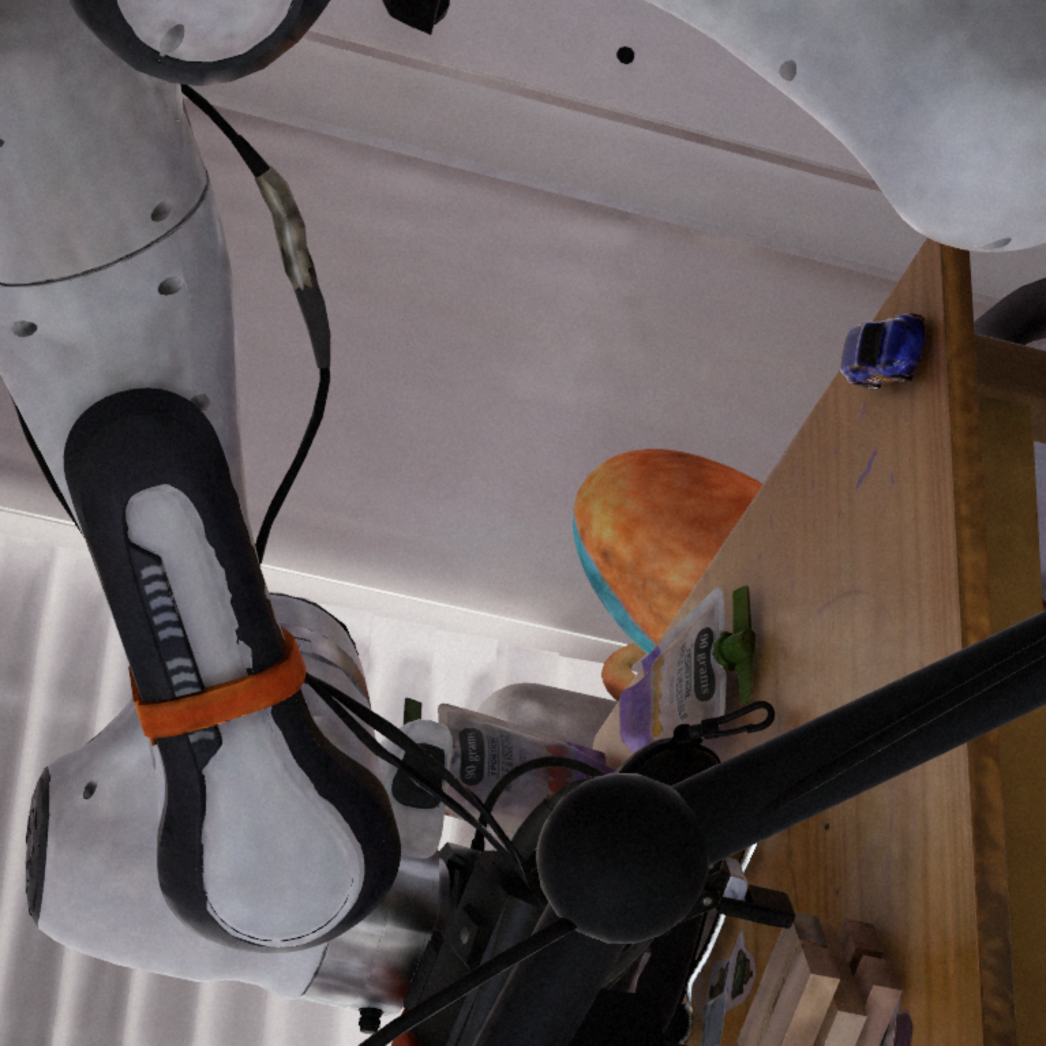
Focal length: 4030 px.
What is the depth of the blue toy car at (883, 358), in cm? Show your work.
Physical size ≈ 3.2 cm
Opposite edges: (883, 320), (883, 382)
Size in pixels = 382 − 320 = 62 px
Depth = focal length × physical size ÷ size in pixels = 4030 × 3.2 ÷ 62 = 208.0 cm
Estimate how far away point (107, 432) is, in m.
1.57
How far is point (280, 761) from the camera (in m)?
1.63
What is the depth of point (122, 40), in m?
1.47
